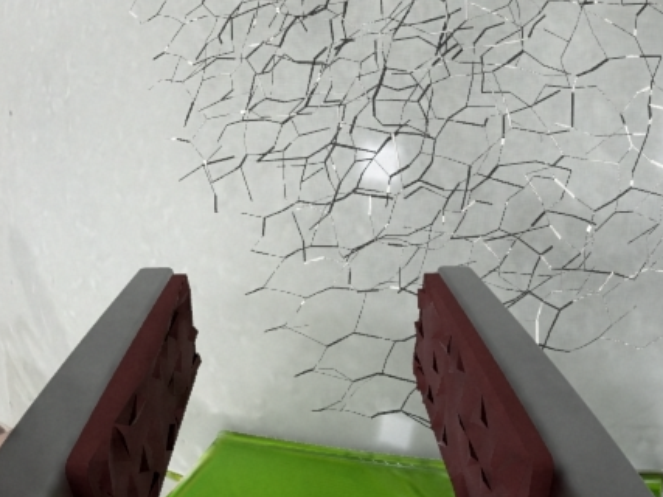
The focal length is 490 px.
forward distance from the jaw tips along the gripper's axis to the surface at column 78, row 75 (cm):
16
the surface at column 78, row 75 left/right of gripper:
left
required vertical fingertip shift to the surface at column 78, row 75, wrist frame (cm; positive means up):
4
